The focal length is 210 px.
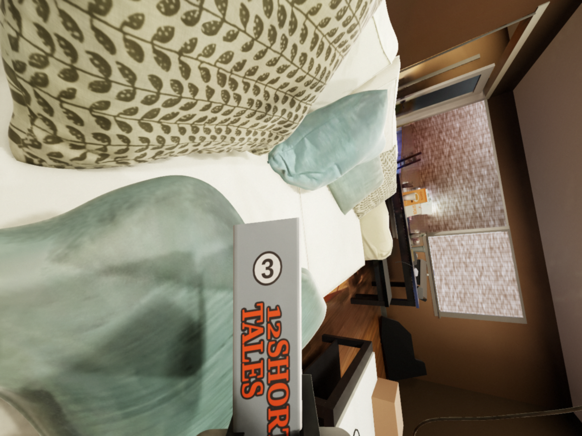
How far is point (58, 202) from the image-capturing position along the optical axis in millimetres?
258

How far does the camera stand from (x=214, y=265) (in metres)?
0.212

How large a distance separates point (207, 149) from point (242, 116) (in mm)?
107

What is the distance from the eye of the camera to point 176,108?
0.821ft

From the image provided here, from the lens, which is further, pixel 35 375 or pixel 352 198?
pixel 352 198

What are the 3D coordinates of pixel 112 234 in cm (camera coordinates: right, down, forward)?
(-14.6, 1.4, 17.1)

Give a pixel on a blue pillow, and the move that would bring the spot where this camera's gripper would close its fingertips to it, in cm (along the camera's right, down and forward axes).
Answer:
(333, 148), offset (13.8, -30.7, 55.5)

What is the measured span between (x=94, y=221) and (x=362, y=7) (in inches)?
15.36

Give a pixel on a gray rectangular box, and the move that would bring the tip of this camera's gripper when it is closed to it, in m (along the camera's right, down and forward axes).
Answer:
(279,246), offset (0.002, -0.078, -0.029)

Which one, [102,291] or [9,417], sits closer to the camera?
[102,291]

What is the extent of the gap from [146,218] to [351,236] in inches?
48.34

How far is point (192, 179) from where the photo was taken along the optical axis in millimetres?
217

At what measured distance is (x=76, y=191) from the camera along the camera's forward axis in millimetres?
273

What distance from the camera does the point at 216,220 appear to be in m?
0.225

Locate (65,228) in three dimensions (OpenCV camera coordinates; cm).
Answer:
(-17.7, 0.8, 16.5)

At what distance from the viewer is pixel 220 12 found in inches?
7.64

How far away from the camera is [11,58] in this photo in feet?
0.602

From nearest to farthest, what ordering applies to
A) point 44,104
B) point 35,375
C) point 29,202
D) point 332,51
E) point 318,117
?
point 35,375 → point 44,104 → point 29,202 → point 332,51 → point 318,117

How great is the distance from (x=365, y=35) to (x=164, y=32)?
21.57 inches
